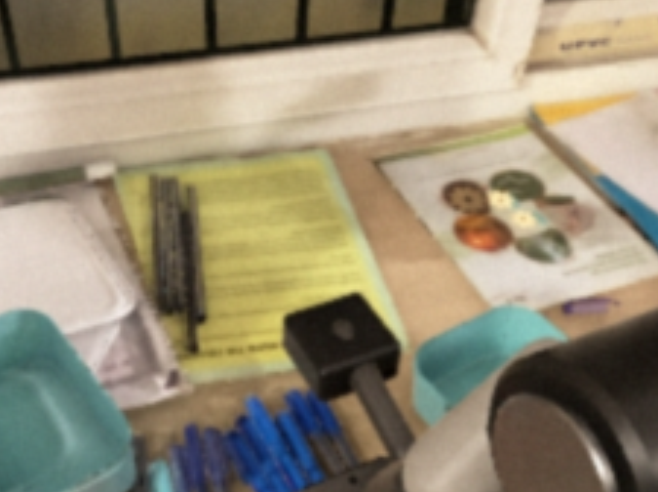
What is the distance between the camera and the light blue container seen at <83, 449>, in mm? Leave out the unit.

566

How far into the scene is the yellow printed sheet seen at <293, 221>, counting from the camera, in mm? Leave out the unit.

795

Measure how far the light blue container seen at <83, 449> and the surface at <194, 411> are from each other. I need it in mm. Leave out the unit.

88

